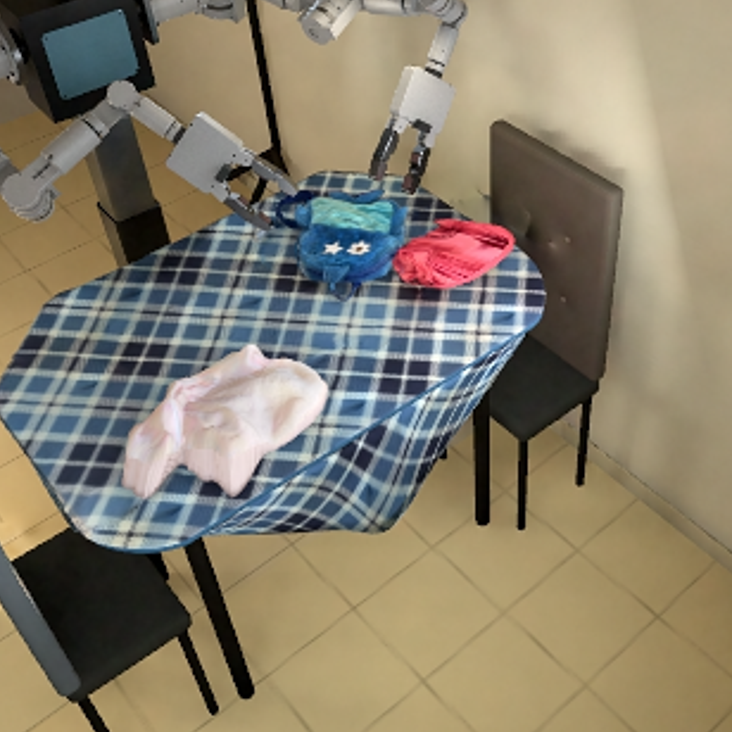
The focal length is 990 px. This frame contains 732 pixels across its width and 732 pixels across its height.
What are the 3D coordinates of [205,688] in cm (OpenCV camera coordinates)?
(-39.1, 79.3, 251.0)

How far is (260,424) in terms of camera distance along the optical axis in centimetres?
204.4

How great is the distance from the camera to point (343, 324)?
7.495 ft

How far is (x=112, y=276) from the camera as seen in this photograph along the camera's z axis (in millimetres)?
2483

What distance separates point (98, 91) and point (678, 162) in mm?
1460

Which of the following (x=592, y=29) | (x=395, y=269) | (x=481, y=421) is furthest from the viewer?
(x=481, y=421)

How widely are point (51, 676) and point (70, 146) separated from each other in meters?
1.175

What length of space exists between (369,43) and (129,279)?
1.079 m

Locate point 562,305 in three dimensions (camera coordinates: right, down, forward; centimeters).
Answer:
(52.2, -16.2, 260.6)

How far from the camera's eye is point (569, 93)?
7.689ft

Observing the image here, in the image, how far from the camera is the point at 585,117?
233.5 centimetres

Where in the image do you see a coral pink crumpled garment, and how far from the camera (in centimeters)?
(431,255), 235.7 centimeters

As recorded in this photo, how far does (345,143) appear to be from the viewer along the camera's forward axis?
340.3 cm

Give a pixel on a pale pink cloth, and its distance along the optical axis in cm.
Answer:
(245, 390), 209.0 cm

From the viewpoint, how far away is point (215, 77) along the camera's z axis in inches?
159.18

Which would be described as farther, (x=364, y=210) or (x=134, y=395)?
(x=364, y=210)

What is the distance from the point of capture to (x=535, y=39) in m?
2.348

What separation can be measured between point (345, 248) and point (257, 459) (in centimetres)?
65.9

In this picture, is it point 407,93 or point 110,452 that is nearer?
point 110,452
